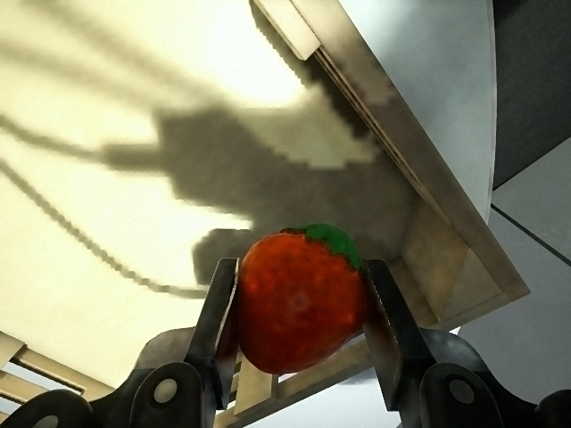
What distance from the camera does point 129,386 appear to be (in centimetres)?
5.8

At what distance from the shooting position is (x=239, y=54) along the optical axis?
11.2 cm

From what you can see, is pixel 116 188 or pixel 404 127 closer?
pixel 404 127

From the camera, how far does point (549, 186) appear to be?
810mm

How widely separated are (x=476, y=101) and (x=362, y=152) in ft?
0.18

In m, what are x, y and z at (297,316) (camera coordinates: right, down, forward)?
(0.003, 0.026, 0.071)

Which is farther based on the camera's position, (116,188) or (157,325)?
(157,325)

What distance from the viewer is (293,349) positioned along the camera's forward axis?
0.07m

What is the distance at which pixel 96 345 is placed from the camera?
8.15 inches

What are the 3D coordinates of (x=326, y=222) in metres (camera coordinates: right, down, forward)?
(0.022, 0.005, 0.151)

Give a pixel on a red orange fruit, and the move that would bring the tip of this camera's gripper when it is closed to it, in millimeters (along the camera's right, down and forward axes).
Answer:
(325,305), offset (5, 2, -26)

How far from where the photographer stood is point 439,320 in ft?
0.40

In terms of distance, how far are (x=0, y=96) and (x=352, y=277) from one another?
16.5 cm

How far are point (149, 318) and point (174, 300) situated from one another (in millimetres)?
28

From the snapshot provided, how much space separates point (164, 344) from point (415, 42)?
0.14 meters

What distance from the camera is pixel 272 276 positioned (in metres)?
0.07

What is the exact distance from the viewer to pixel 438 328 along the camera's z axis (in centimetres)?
12.2

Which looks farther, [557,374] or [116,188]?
[557,374]
